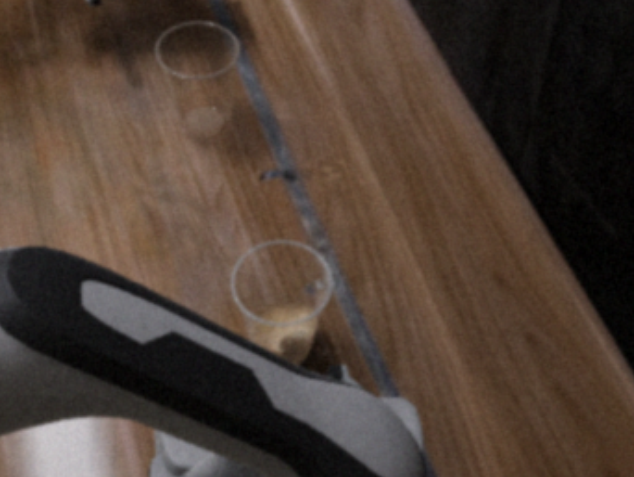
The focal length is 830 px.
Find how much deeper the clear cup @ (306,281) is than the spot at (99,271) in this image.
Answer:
46 centimetres
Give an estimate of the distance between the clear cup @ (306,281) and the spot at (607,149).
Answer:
34 centimetres
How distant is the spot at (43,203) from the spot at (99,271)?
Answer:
64 centimetres
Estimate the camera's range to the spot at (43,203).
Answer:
97 centimetres
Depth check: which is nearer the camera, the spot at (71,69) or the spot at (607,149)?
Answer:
the spot at (607,149)
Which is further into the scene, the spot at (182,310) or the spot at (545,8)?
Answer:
the spot at (545,8)
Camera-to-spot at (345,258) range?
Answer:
95 centimetres
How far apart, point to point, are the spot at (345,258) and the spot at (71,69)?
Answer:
45 centimetres
